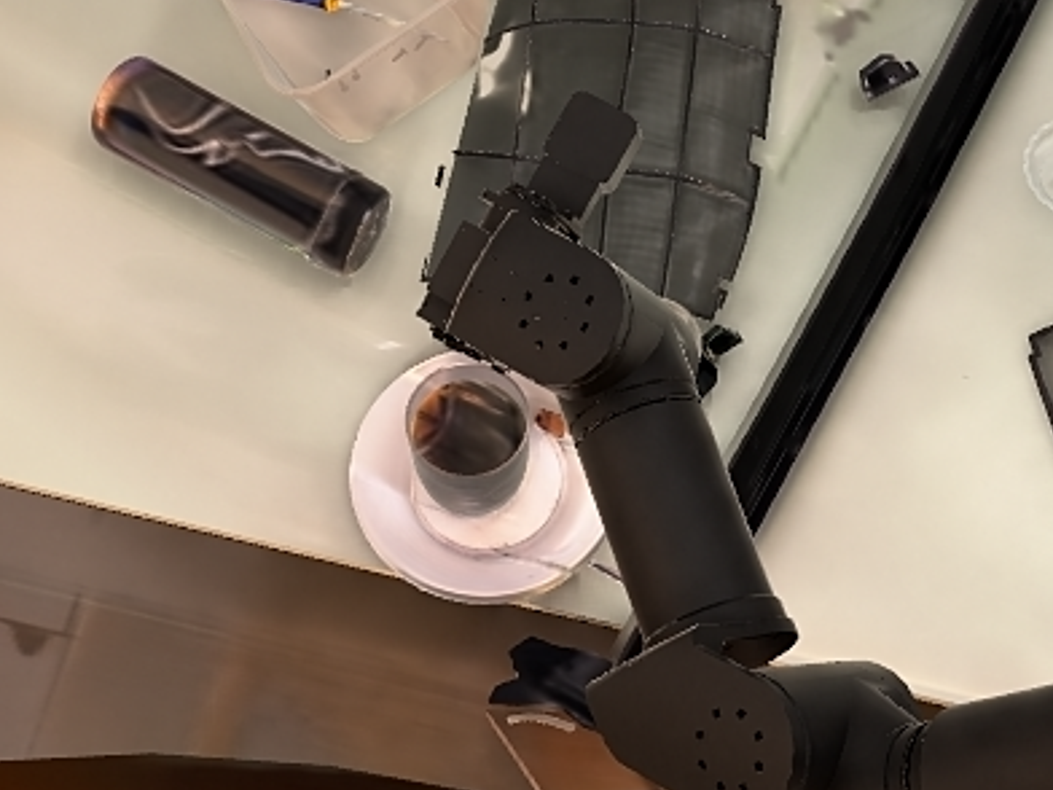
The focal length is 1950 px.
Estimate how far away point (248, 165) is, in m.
1.36
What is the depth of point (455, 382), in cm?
132.3
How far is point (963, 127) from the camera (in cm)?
145.9
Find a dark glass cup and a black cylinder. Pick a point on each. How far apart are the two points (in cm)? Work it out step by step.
Dark glass cup: pixel (474, 447), depth: about 131.0 cm
Black cylinder: pixel (280, 200), depth: about 135.9 cm
Gap in the image plane: about 22.3 cm
Depth gap = 135.9 - 131.0 = 4.9 cm
Straight-line distance = sqrt(gap in the image plane^2 + depth gap^2) = sqrt(22.3^2 + 4.9^2) = 22.8 cm
